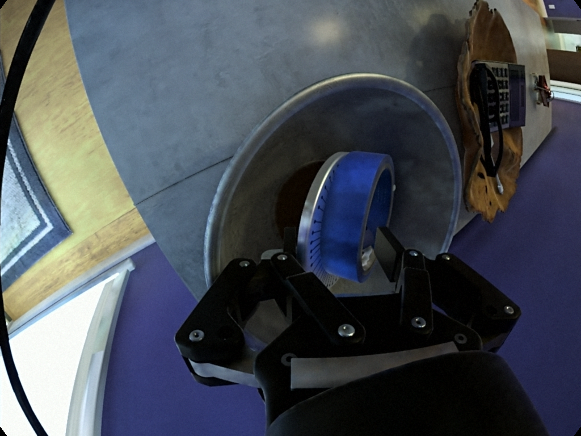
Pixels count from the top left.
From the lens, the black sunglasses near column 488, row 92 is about 8.2 inches away.
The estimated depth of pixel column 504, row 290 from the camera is 9.2 inches.
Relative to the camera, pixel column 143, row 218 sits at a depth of 6.1 inches.
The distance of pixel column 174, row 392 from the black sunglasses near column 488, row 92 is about 23.1 inches.
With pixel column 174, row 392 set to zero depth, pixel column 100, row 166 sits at 16.8 inches.
